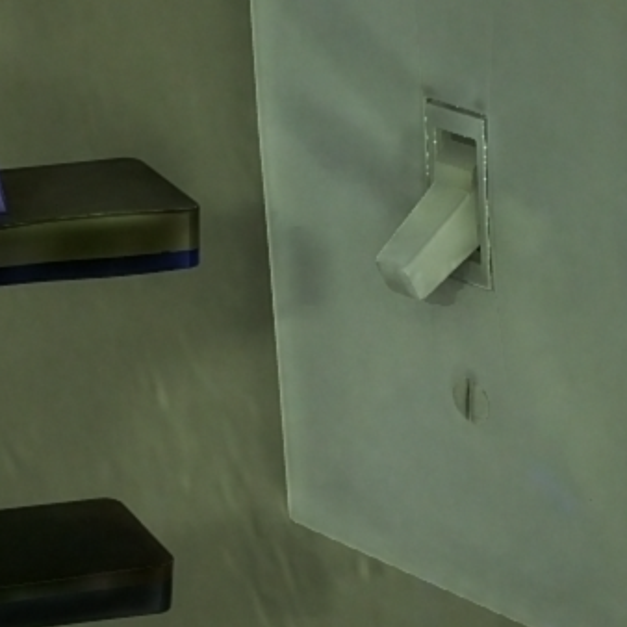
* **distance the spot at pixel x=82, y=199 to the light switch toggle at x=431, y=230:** 1.9 inches
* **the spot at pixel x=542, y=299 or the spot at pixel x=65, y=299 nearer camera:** the spot at pixel x=542, y=299
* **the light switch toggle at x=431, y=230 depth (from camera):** 15.9 inches
